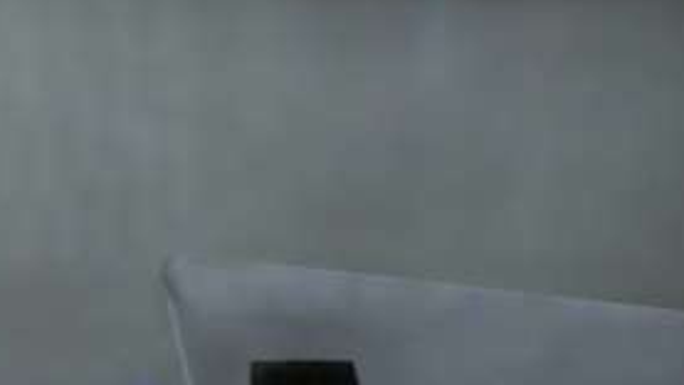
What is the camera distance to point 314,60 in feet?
0.40

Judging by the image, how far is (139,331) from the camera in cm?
16.3

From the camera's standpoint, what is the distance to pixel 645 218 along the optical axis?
0.422ft

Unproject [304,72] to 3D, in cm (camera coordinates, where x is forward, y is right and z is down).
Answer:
(12.2, -0.4, -1.4)

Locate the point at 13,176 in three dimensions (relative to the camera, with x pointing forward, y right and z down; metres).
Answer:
(0.143, -0.045, -0.002)

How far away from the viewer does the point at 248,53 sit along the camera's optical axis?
121 mm

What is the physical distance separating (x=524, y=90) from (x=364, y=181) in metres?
0.02

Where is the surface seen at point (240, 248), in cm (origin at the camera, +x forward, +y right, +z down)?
(14.5, -1.4, 0.8)

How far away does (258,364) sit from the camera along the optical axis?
11.6 cm

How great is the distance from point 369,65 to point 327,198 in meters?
0.02

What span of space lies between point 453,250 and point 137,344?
0.184 ft

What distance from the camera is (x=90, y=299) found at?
0.524 ft

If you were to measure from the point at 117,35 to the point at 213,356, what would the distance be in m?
0.05

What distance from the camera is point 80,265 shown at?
154mm

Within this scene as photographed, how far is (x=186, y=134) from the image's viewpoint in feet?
0.43

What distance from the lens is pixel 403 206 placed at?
0.440ft
